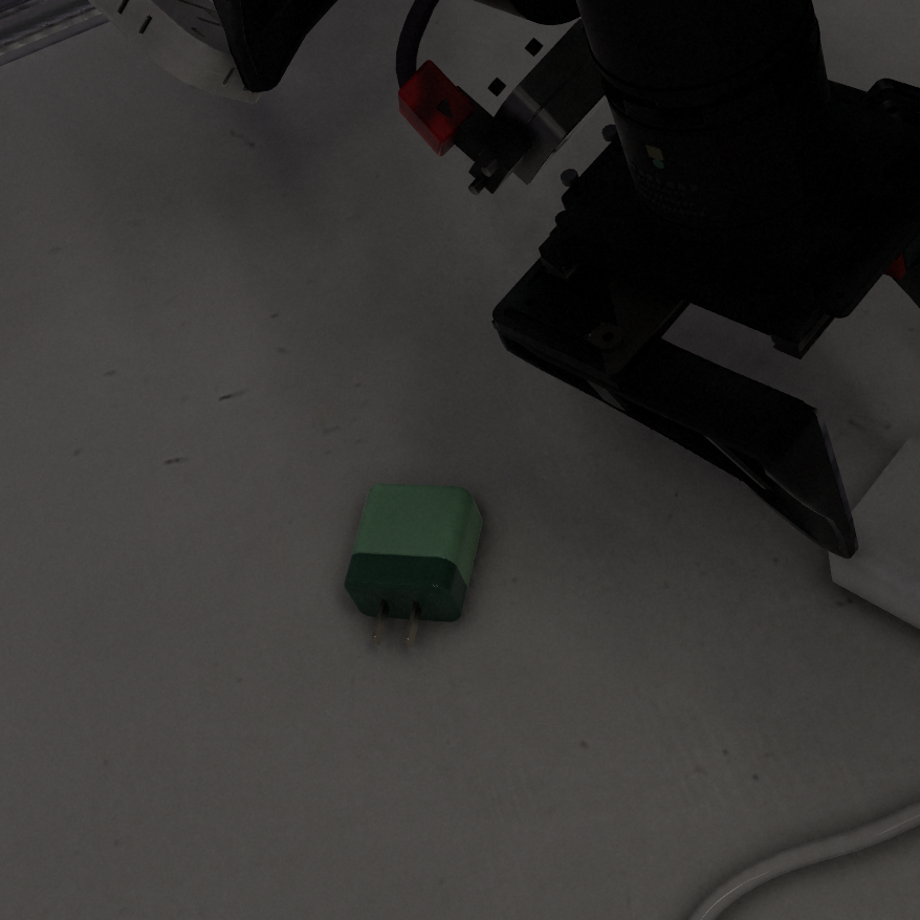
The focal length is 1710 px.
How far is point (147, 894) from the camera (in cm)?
60.6
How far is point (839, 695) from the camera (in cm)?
58.2
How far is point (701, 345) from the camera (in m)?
0.68
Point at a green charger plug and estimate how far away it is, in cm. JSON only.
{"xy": [404, 582], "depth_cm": 61.7}
